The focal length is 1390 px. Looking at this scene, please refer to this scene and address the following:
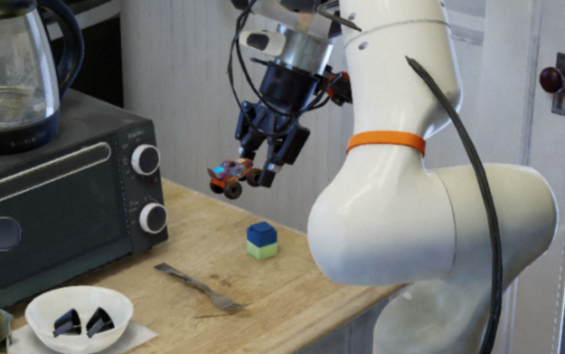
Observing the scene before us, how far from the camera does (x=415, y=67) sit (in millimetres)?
1364

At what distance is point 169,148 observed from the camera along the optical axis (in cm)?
377.5

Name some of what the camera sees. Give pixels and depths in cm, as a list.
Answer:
- silver fork (228, 305): 189.6 cm
- toy monster truck (220, 178): 200.1 cm
- blue block (261, 233): 200.9 cm

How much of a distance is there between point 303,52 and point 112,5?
65.89 inches

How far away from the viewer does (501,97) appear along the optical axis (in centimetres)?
297.8

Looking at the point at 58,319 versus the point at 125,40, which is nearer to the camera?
the point at 58,319

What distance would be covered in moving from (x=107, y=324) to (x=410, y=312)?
1.796 ft

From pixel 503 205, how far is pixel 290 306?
0.60 m

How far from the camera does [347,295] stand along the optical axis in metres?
1.93

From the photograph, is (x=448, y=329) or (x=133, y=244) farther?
(x=133, y=244)

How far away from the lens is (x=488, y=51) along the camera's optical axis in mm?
2963

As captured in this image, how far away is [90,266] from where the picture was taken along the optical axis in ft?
6.33

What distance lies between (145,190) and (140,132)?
0.279ft

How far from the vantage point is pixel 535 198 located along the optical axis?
136.8cm

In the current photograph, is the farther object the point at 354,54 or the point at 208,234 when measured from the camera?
the point at 208,234

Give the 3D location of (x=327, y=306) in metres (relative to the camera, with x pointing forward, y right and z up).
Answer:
(1.900, 0.062, -0.176)

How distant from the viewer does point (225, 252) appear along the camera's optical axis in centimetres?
204.2

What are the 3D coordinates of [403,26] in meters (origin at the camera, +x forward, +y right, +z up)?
(1.376, 0.120, 0.148)
